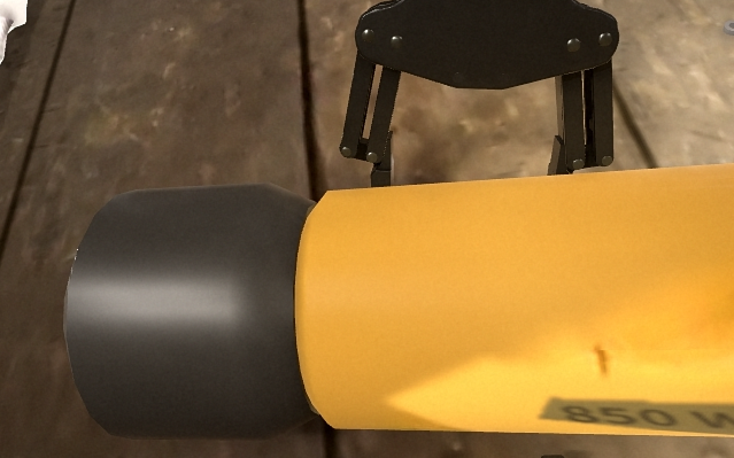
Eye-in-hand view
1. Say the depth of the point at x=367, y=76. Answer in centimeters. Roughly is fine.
22 cm
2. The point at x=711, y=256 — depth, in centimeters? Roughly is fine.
15 cm
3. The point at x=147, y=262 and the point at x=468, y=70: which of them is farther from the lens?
the point at x=468, y=70
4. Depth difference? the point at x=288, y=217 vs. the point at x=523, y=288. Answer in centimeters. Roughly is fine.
3 cm
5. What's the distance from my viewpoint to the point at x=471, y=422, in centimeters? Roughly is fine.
18 cm
